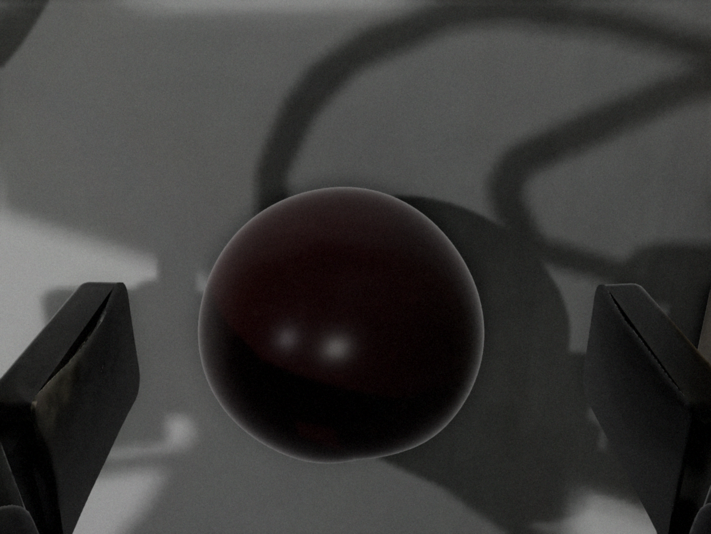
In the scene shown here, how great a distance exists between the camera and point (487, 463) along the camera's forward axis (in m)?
0.181

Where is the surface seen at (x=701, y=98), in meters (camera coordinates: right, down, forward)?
(0.073, -0.036, 0.147)

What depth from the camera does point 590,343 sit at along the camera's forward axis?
0.118m

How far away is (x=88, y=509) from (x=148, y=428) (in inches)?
1.25

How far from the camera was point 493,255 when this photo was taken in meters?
0.160

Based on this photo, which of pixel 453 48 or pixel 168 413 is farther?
pixel 168 413

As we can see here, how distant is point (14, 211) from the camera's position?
15.5 centimetres

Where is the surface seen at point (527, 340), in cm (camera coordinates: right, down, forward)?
(4.2, 1.8, 16.8)

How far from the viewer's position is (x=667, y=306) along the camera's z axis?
165 millimetres

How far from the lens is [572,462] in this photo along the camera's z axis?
18.1 cm

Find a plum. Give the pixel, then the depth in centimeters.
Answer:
(295, 364), 11.3 centimeters

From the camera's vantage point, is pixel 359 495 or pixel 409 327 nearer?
pixel 409 327

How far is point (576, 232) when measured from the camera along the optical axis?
15.8cm

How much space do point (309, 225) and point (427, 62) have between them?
0.048m

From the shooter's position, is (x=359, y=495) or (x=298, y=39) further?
(x=359, y=495)

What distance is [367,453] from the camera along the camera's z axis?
123 mm

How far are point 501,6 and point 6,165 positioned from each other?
0.110 metres

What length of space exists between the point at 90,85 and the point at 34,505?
0.091 m
